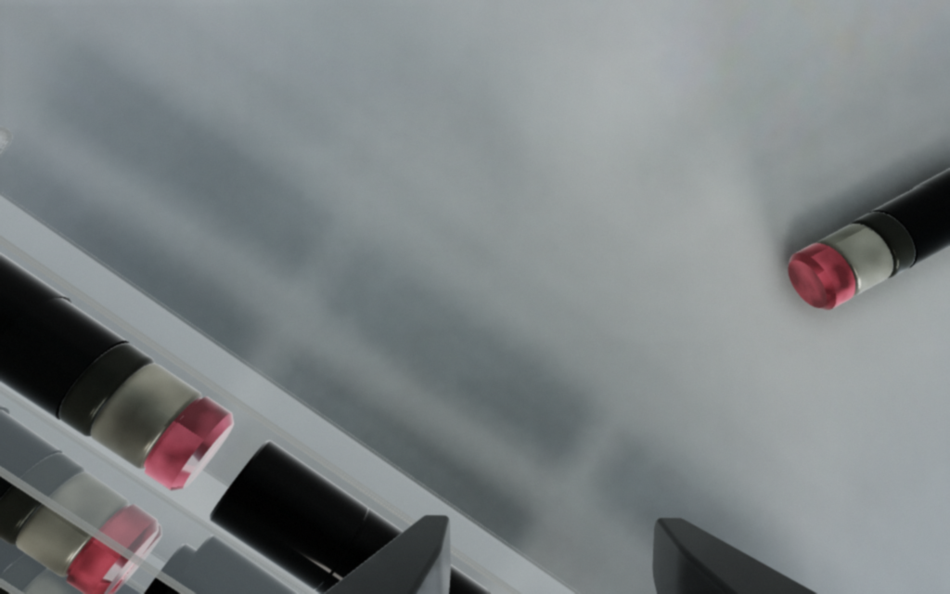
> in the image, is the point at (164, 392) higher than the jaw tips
Yes.
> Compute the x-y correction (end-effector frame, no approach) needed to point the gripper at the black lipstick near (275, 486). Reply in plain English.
Slide 0.051 m to the left and 0.002 m up.
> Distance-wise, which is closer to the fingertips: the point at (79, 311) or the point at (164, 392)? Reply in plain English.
I'd say the point at (164, 392).
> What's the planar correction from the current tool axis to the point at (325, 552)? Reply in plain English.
Translate 0.041 m to the left and 0.010 m down.
